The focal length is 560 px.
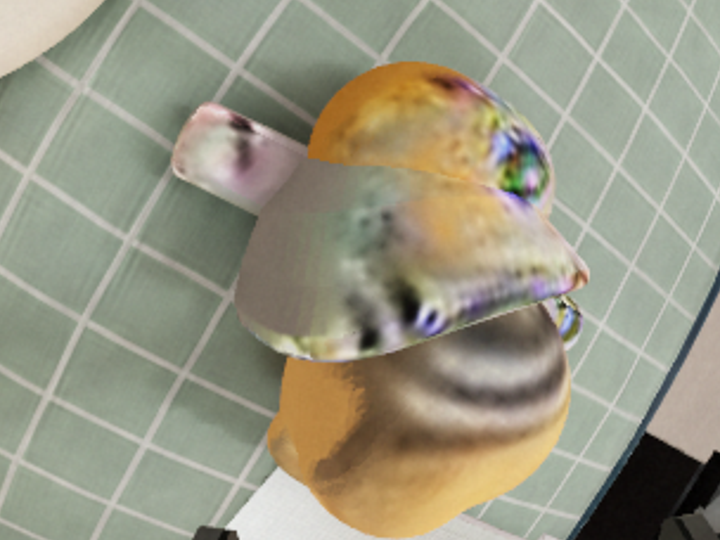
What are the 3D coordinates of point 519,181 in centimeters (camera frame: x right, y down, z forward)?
(4.8, -2.6, 16.3)

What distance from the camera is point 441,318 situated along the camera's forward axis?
0.453 feet

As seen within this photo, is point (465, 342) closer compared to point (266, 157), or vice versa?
point (465, 342)

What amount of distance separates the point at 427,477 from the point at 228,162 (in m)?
0.111

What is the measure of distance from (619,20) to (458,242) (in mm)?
205

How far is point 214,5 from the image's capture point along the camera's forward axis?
19.4 cm

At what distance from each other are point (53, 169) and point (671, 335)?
1.180 ft

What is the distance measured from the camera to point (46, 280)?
0.200 meters

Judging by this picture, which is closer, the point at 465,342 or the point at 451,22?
the point at 465,342

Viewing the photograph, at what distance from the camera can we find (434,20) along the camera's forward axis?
0.744 ft

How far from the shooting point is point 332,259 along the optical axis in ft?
0.478

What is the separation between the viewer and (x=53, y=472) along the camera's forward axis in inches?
8.61

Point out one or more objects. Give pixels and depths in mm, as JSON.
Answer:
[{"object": "orange toy", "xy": [394, 185], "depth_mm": 151}]

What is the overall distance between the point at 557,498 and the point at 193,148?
0.300 m

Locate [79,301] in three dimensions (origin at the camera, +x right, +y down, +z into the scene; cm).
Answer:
(-11.2, 1.6, 20.7)

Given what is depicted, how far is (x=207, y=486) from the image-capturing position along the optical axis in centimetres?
24.5

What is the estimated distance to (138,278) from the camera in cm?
21.3

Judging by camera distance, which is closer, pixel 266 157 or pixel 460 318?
pixel 460 318
